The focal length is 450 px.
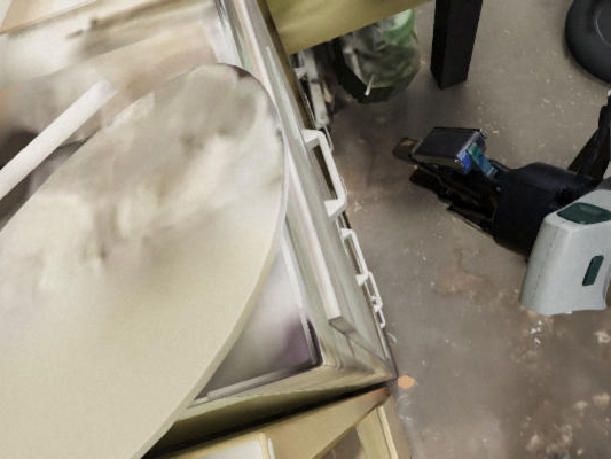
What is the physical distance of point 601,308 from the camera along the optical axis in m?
0.30

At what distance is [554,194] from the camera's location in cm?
31.4

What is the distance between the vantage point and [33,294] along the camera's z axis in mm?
179

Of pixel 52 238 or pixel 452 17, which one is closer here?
pixel 52 238

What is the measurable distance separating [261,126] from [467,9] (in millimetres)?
1517

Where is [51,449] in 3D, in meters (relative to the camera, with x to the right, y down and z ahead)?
(-0.088, 0.076, 0.158)

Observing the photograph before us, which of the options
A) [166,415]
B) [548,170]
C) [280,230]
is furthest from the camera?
[548,170]

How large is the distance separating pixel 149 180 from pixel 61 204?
0.04 meters

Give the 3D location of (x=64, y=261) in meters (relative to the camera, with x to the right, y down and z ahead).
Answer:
(-0.096, 0.013, 0.181)

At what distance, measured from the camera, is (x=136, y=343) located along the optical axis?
16.4 centimetres

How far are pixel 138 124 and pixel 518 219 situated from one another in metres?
0.27

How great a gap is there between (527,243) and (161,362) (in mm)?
276

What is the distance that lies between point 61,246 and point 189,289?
6.1cm

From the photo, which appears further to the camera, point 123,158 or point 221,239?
point 123,158

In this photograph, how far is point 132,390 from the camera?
15.9cm

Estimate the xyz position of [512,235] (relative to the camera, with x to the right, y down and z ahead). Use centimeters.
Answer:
(15.8, 0.5, 33.7)

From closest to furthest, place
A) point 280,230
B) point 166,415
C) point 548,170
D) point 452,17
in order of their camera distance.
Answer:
point 166,415 → point 280,230 → point 548,170 → point 452,17

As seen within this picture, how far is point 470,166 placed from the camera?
13.62 inches

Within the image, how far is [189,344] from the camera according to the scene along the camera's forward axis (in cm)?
16.0

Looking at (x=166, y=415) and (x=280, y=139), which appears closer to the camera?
(x=166, y=415)

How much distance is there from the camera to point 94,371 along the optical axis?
0.16 metres

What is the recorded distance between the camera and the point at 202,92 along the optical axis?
0.637 ft

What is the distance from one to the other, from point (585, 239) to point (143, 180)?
0.24 meters
